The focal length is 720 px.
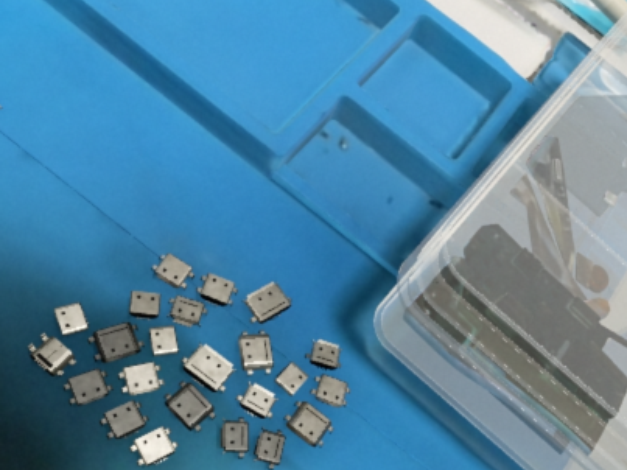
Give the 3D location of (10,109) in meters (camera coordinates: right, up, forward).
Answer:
(-0.073, 0.029, 0.181)

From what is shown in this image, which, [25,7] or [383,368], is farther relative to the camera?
[25,7]

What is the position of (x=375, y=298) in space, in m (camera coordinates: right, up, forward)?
(0.016, -0.016, 0.185)

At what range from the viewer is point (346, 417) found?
0.551ft

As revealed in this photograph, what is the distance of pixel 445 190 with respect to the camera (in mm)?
202

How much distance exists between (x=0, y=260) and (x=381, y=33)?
0.397 feet

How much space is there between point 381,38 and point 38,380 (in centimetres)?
13.2

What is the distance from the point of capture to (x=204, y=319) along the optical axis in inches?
6.69

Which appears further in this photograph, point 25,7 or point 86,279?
point 25,7

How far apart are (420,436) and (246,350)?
0.05 m

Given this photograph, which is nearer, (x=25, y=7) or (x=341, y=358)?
(x=341, y=358)

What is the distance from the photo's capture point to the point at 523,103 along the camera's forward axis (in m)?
0.22

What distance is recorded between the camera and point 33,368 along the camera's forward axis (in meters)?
0.15

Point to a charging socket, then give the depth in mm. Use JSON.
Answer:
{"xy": [254, 346], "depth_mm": 165}

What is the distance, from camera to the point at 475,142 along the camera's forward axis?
0.21 meters

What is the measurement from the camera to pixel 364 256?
0.625 ft

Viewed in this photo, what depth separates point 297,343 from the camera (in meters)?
0.17
